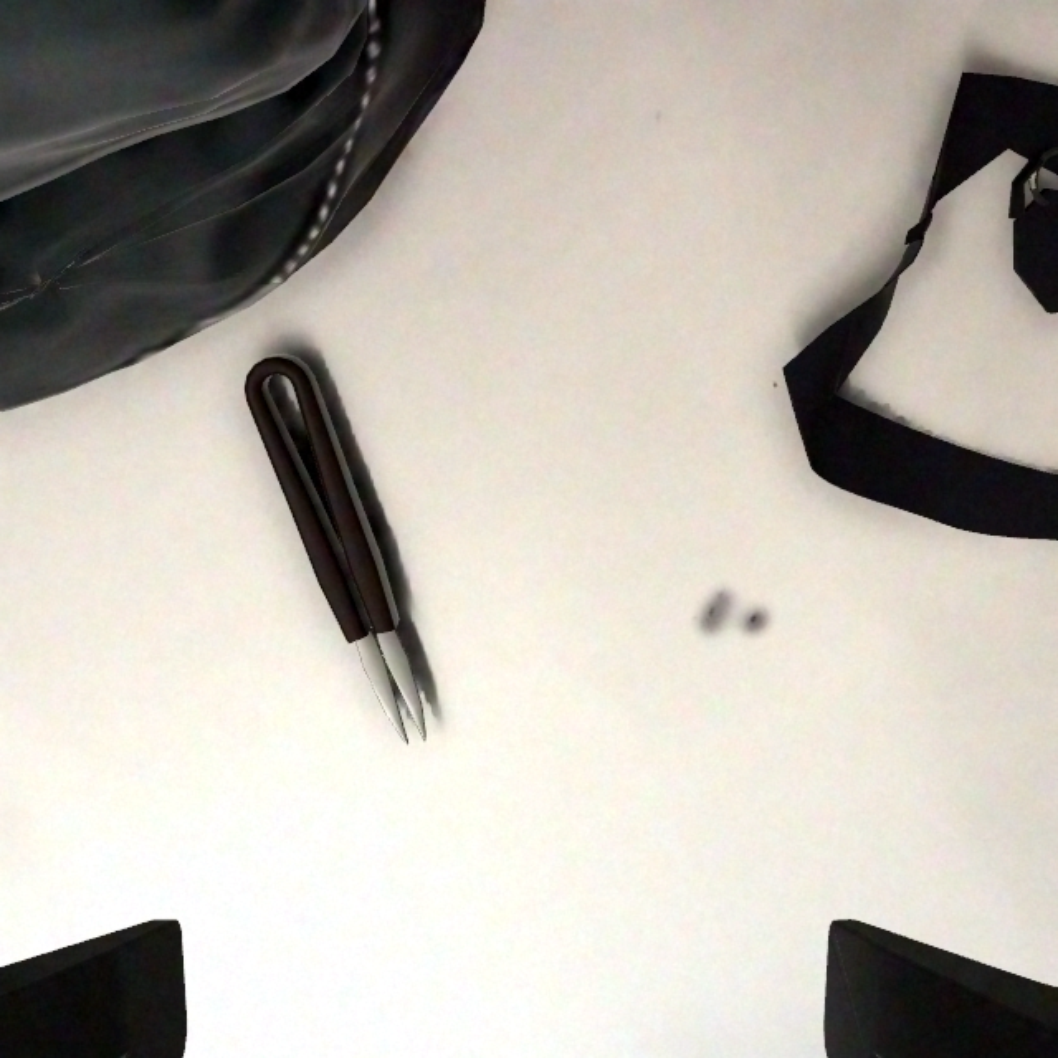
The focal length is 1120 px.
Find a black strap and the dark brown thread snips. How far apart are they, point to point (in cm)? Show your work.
Black strap: pixel (845, 448), depth ~ 26.4 cm
Dark brown thread snips: pixel (356, 615), depth ~ 28.0 cm
Gap in the image plane ~ 12.5 cm
Depth gap = 28.0 - 26.4 = 1.6 cm
Distance = sqrt(gap in the image plane**2 + depth gap**2) = sqrt(12.5**2 + 1.6**2) = 12.6 cm
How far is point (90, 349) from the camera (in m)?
0.234
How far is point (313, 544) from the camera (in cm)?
27.4
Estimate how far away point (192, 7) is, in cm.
10.4
